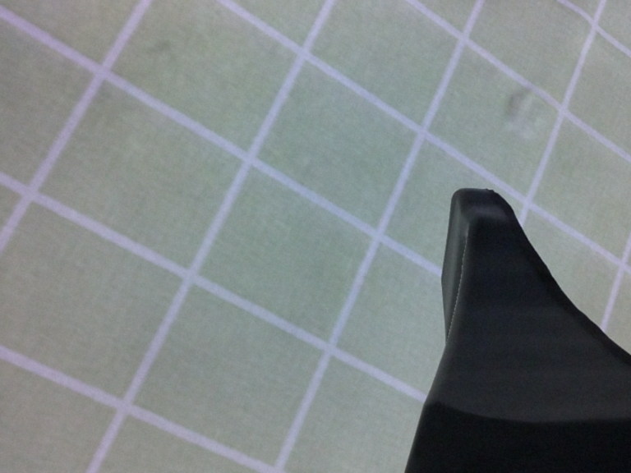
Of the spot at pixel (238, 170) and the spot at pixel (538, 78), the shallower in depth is the spot at pixel (238, 170).
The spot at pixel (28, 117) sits 18.3 cm from the camera.
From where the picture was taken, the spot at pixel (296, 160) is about 21.2 cm away.
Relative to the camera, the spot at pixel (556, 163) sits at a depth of 25.2 cm.
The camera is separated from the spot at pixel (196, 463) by 19.0 cm.
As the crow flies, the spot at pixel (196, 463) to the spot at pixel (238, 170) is 8.3 cm.
